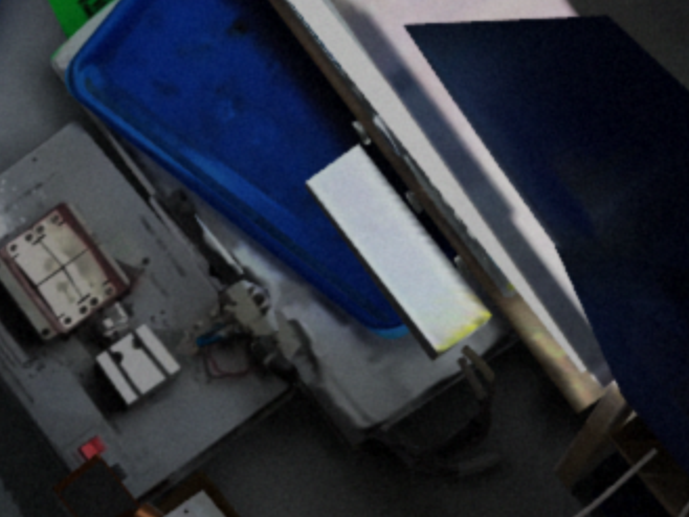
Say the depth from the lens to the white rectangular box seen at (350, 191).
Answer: 4.21 metres
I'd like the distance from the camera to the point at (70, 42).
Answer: 4.51 metres
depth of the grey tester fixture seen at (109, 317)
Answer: 4.47 metres
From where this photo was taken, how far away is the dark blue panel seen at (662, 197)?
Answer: 3.98 metres
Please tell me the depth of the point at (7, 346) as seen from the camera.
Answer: 4.46 metres
